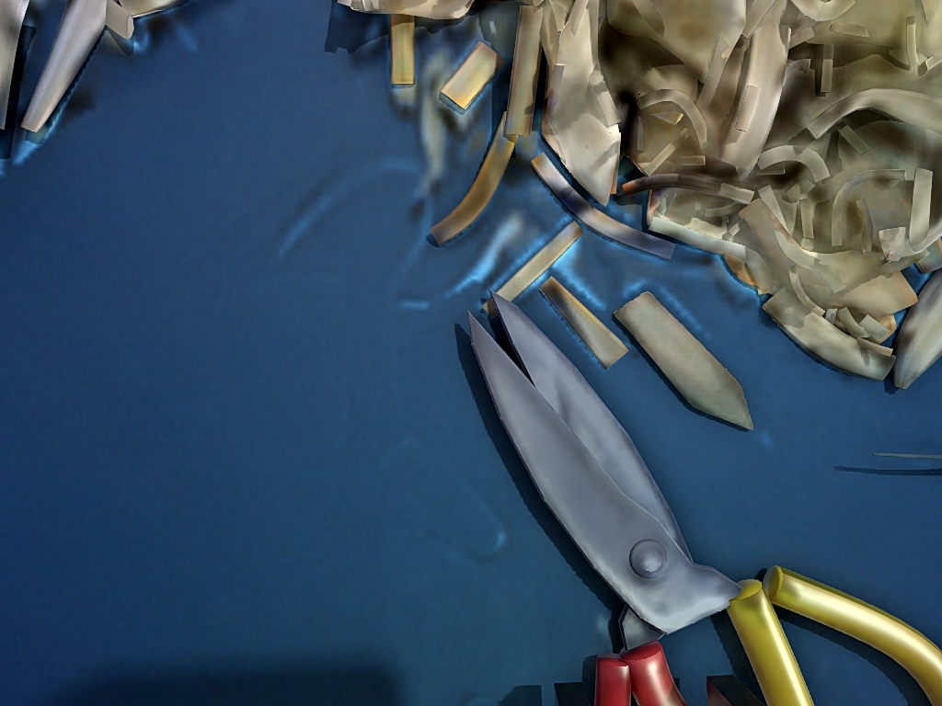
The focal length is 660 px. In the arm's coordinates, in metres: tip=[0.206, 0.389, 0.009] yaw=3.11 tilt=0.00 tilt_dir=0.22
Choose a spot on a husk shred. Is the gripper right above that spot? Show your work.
Husk shred: pixel (642, 244)
Going straight down, the gripper lands at: (634, 693)
Error right in the picture ~ 0.012 m
Error up in the picture ~ 0.128 m
Picture right, in the arm's axes = (cos(yaw), sin(yaw)) = (cos(3.11), sin(3.11)) = (-1.000, 0.032)
Picture up, in the arm's axes = (-sin(yaw), cos(yaw)) = (-0.032, -1.000)
Move = error right * picture right + error up * picture up = 0.012 * (-1.000, 0.032) + 0.128 * (-0.032, -1.000) = (-0.016, -0.128) m
Goal = tip + move = (0.206, 0.389) + (-0.016, -0.128) = (0.190, 0.261) m
Distance to move = sqrt((-0.016)**2 + (-0.128)**2) = 0.129 m
Lined up (within 0.02 m)? 0.129 >= 0.02, so no
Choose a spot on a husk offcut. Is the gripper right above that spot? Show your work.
Husk offcut: pixel (676, 359)
Going straight down, the gripper lands at: (634, 693)
Error right in the picture ~ 0.020 m
Error up in the picture ~ 0.094 m
Picture right, in the arm's axes = (cos(yaw), sin(yaw)) = (cos(3.11), sin(3.11)) = (-1.000, 0.032)
Picture up, in the arm's axes = (-sin(yaw), cos(yaw)) = (-0.032, -1.000)
Move = error right * picture right + error up * picture up = 0.020 * (-1.000, 0.032) + 0.094 * (-0.032, -1.000) = (-0.023, -0.093) m
Goal = tip + move = (0.206, 0.389) + (-0.023, -0.093) = (0.183, 0.296) m
Distance to move = sqrt((-0.023)**2 + (-0.093)**2) = 0.096 m
Lined up (within 0.02 m)? 0.096 >= 0.02, so no
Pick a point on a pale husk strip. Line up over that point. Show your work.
Pale husk strip: pixel (56, 80)
Going straight down, the gripper lands at: (634, 693)
Error right in the picture ~ -0.162 m
Error up in the picture ~ 0.186 m
Picture right, in the arm's axes = (cos(yaw), sin(yaw)) = (cos(3.11), sin(3.11)) = (-1.000, 0.032)
Picture up, in the arm's axes = (-sin(yaw), cos(yaw)) = (-0.032, -1.000)
Move = error right * picture right + error up * picture up = -0.162 * (-1.000, 0.032) + 0.186 * (-0.032, -1.000) = (0.156, -0.191) m
Goal = tip + move = (0.206, 0.389) + (0.156, -0.191) = (0.362, 0.198) m
Distance to move = sqrt(0.156**2 + (-0.191)**2) = 0.247 m
Lined up before the move (within 0.02 m)? 0.247 >= 0.02, so no
